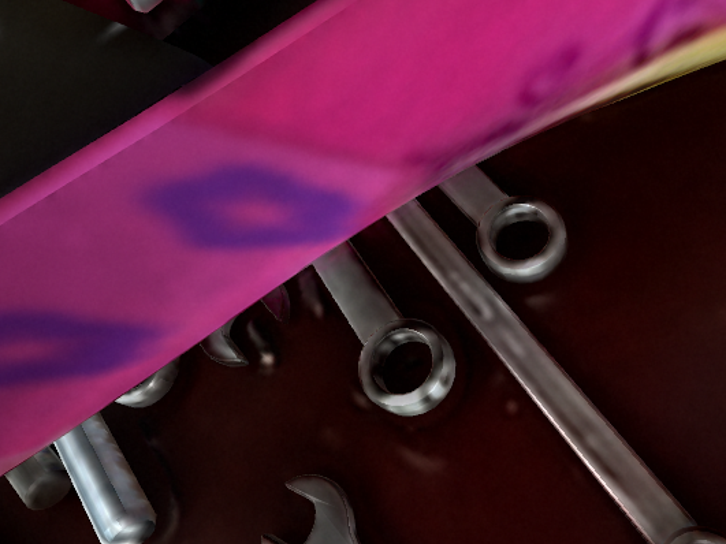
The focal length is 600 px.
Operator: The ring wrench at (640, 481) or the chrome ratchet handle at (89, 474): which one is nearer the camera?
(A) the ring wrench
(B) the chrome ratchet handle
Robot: (A) the ring wrench
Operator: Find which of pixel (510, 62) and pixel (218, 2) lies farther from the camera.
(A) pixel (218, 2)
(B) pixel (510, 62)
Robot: (A) pixel (218, 2)
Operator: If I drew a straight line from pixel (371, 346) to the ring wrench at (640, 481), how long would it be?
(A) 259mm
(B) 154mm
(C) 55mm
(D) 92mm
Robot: (C) 55mm
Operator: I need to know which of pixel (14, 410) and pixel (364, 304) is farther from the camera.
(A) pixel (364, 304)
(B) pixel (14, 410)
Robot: (A) pixel (364, 304)
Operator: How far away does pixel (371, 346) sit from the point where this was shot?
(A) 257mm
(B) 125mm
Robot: (B) 125mm
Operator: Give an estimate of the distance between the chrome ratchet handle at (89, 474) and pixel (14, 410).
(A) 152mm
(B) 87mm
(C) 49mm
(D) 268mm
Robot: (B) 87mm
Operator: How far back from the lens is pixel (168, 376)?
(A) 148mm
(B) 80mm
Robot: (A) 148mm
